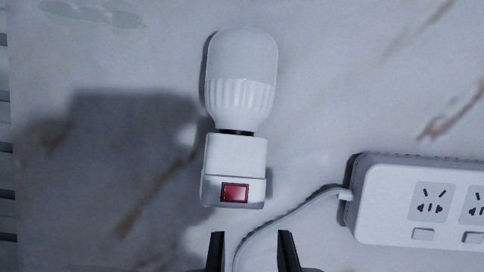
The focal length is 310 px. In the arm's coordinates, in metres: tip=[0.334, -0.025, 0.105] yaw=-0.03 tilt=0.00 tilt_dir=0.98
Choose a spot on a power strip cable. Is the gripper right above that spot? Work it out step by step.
Power strip cable: at (278, 222)
Going straight down, the gripper lands at: (249, 205)
Error right in the image ~ 0.028 m
Error up in the image ~ -0.047 m
Image right, in the arm's axes = (cos(yaw), sin(yaw)) = (cos(-0.03), sin(-0.03)) = (1.000, -0.030)
Image up, in the arm's axes = (-sin(yaw), cos(yaw)) = (0.030, 1.000)
Move = error right * image right + error up * image up = 0.028 * (1.000, -0.030) + (-0.047) * (0.030, 1.000) = (0.027, -0.048) m
Goal = tip + move = (0.334, -0.025) + (0.027, -0.048) = (0.361, -0.073) m
Distance to move = sqrt(0.027**2 + (-0.048)**2) = 0.055 m
Lined up (within 0.02 m)? 0.055 >= 0.02, so no
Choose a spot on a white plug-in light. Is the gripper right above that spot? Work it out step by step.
White plug-in light: at (240, 176)
Going straight down, the gripper lands at: (249, 205)
Error right in the image ~ -0.006 m
Error up in the image ~ 0.026 m
Image right, in the arm's axes = (cos(yaw), sin(yaw)) = (cos(-0.03), sin(-0.03)) = (1.000, -0.030)
Image up, in the arm's axes = (-sin(yaw), cos(yaw)) = (0.030, 1.000)
Move = error right * image right + error up * image up = -0.006 * (1.000, -0.030) + 0.026 * (0.030, 1.000) = (-0.005, 0.026) m
Goal = tip + move = (0.334, -0.025) + (-0.005, 0.026) = (0.329, 0.001) m
Distance to move = sqrt((-0.005)**2 + 0.026**2) = 0.026 m
Lined up (within 0.02 m)? 0.026 >= 0.02, so no
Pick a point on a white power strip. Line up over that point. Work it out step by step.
White power strip: at (437, 220)
Going straight down, the gripper lands at: (249, 205)
Error right in the image ~ 0.153 m
Error up in the image ~ -0.029 m
Image right, in the arm's axes = (cos(yaw), sin(yaw)) = (cos(-0.03), sin(-0.03)) = (1.000, -0.030)
Image up, in the arm's axes = (-sin(yaw), cos(yaw)) = (0.030, 1.000)
Move = error right * image right + error up * image up = 0.153 * (1.000, -0.030) + (-0.029) * (0.030, 1.000) = (0.152, -0.034) m
Goal = tip + move = (0.334, -0.025) + (0.152, -0.034) = (0.486, -0.059) m
Distance to move = sqrt(0.152**2 + (-0.034)**2) = 0.156 m
Lined up to begin with (within 0.02 m)? 0.156 >= 0.02, so no
